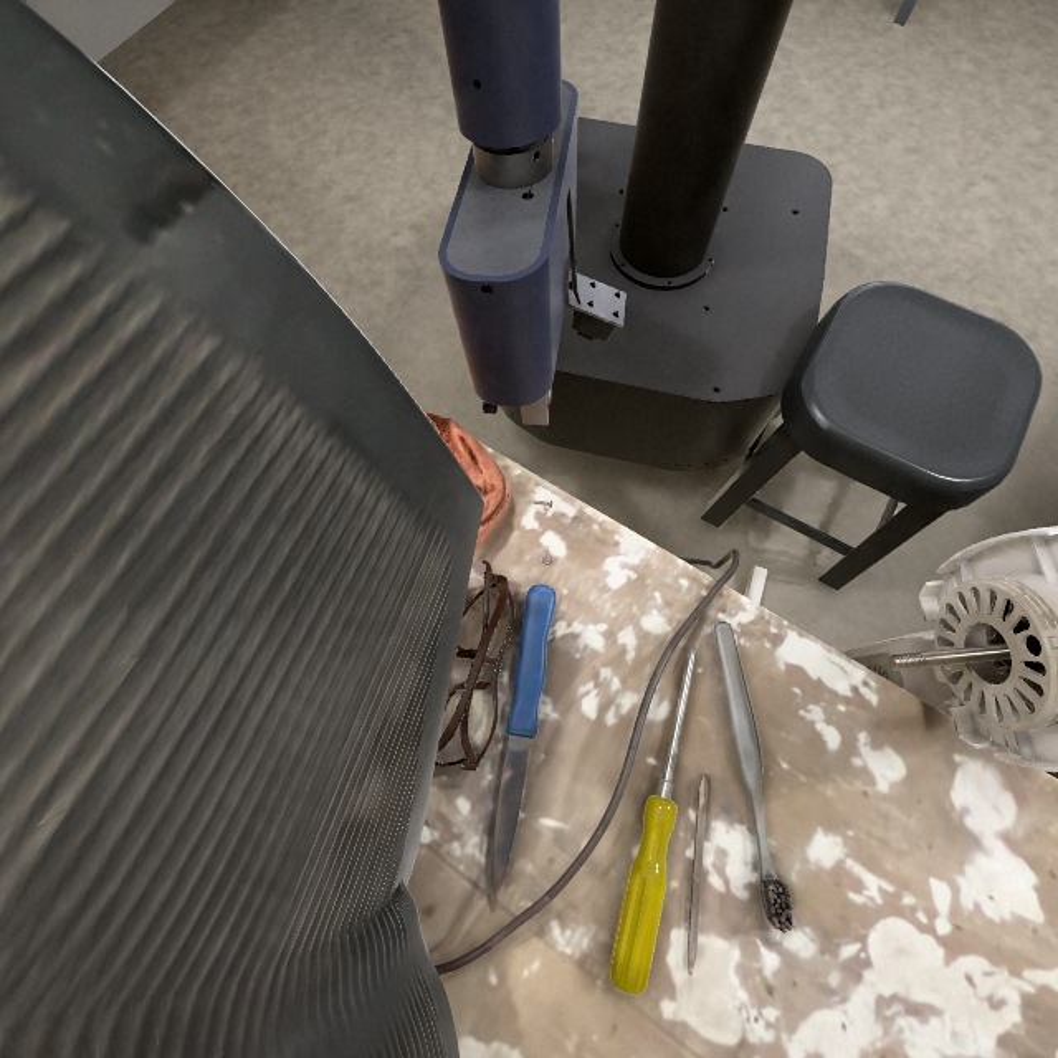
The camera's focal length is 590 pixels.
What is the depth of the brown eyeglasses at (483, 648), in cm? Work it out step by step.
Actual size: about 13.7 cm
Opposite edges: (461, 766), (497, 575)
Size in the image = sqrt((497 - 461)^2 + (766 - 575)^2) = 194 px
Depth = focal length * actual size / size in the image = 590 * 13.7 / 194 = 41.7 cm
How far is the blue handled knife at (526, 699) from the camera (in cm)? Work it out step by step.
Actual size: about 21.4 cm
Opposite edges: (496, 902), (543, 585)
Size in the image = sqrt((543 - 496)^2 + (902 - 585)^2) = 320 px
Depth = focal length * actual size / size in the image = 590 * 21.4 / 320 = 39.5 cm
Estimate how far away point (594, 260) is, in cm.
106.4
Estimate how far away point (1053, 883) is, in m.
0.389
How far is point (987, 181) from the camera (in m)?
1.634
